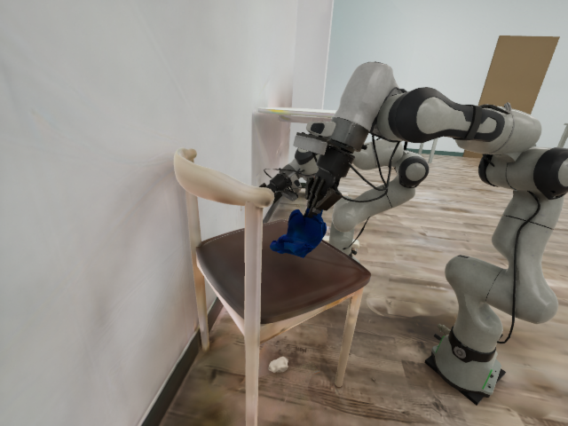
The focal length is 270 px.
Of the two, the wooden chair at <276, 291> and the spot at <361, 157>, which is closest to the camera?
The wooden chair at <276, 291>

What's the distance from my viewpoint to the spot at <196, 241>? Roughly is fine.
About 75 centimeters

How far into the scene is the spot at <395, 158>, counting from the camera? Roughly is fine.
About 105 centimeters

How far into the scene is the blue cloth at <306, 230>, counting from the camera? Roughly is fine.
About 64 centimeters

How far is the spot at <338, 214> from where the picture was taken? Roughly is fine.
About 111 centimeters

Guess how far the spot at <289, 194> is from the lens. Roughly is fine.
About 123 centimeters

